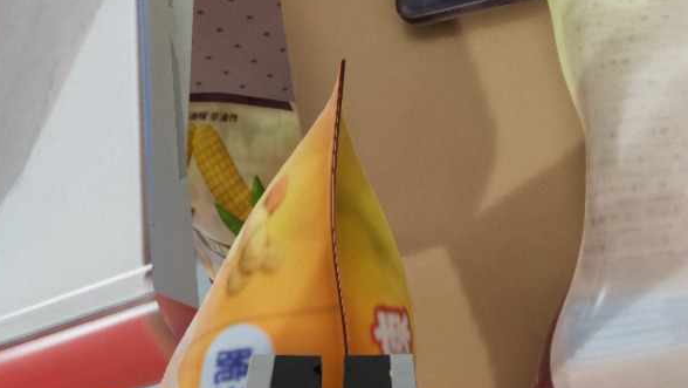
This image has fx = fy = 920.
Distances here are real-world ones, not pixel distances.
point-to-point distance pixel <336, 127>–pixel <632, 295> - 5.7 inches
point-to-point distance pixel <580, 158>–pixel <428, 293> - 3.6 inches
point-to-point distance pixel <680, 297>–pixel <296, 373> - 7.1 inches
more remote of pixel <336, 127> and pixel <680, 297> - pixel <680, 297>
camera proximity pixel <580, 158> vs pixel <296, 373> - pixel <296, 373>
